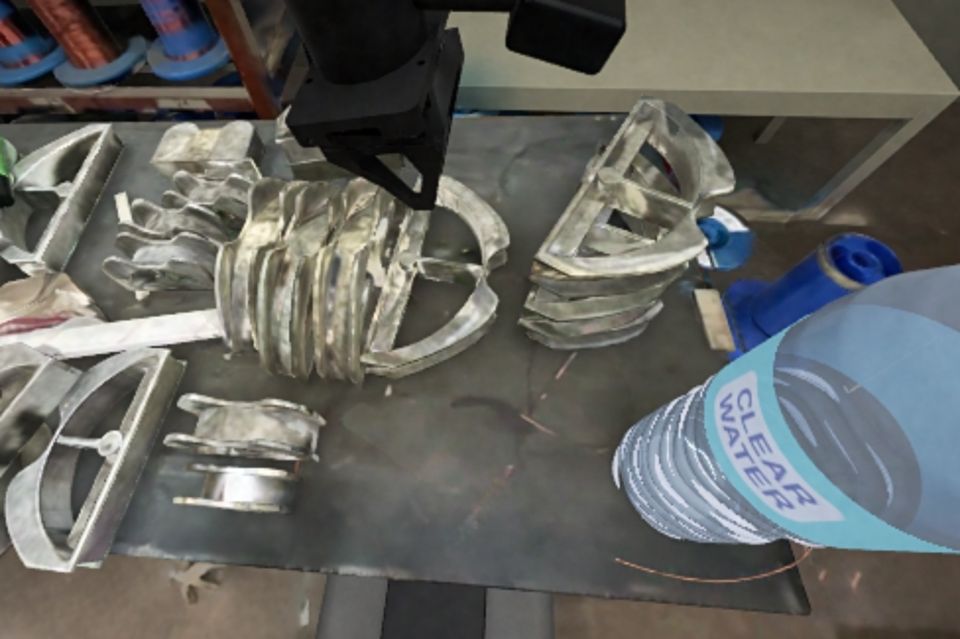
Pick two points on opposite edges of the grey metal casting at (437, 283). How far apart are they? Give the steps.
True size ≈ 9.2 cm
Edge pixels: (389, 268), (497, 303)
Size in pixels = √((497 − 389)² + (303 − 268)²) = 114 px
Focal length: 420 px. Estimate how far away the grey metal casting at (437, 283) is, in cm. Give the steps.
Distance from the camera = focal length × true size / size in pixels = 420 × 9.2 / 114 = 33.9 cm
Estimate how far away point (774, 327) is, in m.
0.892
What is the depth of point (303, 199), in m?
0.330
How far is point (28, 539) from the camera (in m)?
0.267
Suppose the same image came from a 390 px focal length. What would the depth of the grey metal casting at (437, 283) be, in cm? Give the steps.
Distance from the camera = focal length × true size / size in pixels = 390 × 9.2 / 114 = 31.5 cm
